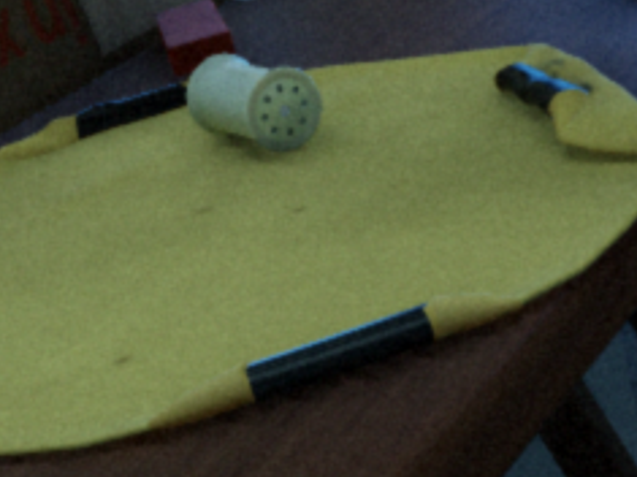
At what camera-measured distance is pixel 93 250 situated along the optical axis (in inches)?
21.83

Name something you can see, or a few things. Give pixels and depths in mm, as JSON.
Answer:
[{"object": "white spool", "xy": [242, 104], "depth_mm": 597}, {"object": "red block", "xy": [199, 23], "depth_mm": 788}, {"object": "yellow cloth", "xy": [93, 229], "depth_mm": 576}]

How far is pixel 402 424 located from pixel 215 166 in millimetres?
232

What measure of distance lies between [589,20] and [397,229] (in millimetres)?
204

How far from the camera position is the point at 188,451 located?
15.98 inches

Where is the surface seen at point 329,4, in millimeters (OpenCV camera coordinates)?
(5, -110, 818)

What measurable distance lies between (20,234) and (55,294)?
73 mm

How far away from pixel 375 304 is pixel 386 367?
3.4cm

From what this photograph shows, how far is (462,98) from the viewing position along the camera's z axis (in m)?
0.608

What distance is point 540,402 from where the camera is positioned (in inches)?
15.97

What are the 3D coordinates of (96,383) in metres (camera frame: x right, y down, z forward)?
(-0.057, 0.037, 0.451)

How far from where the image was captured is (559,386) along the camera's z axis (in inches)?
16.30

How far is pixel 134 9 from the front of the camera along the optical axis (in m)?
0.835

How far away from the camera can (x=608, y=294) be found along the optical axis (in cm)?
44.2

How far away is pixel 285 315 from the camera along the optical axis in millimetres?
462
